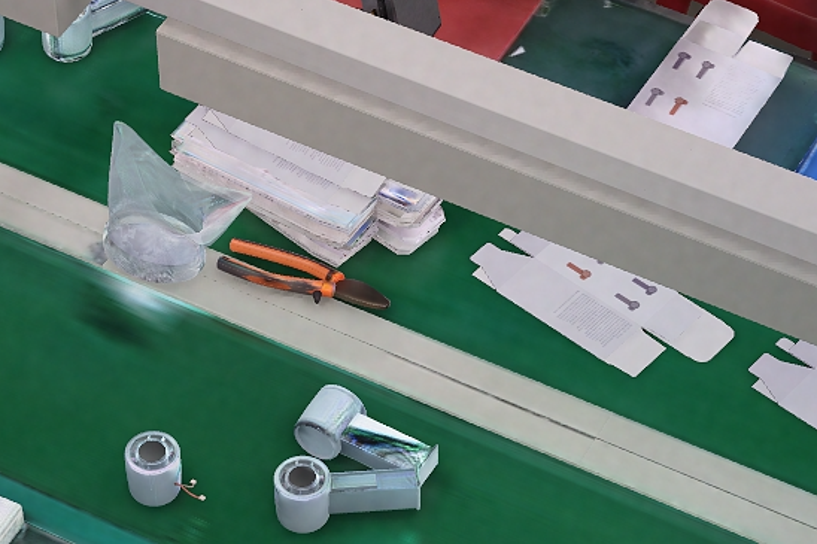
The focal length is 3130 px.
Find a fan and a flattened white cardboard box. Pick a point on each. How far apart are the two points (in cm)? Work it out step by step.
Fan: pixel (330, 432), depth ≈ 332.1 cm
Flattened white cardboard box: pixel (555, 273), depth ≈ 353.9 cm
Offset across the image ≈ 30.1 cm
Depth offset = 353.9 - 332.1 = 21.8 cm
Distance = √(offset across the image² + depth offset²) = √(30.1² + 21.8²) = 37.2 cm
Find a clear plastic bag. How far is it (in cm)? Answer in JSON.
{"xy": [137, 228], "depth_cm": 348.4}
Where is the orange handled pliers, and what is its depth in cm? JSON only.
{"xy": [340, 288], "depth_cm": 350.3}
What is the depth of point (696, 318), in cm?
349.2
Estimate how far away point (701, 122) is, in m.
3.62
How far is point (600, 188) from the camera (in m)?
2.07
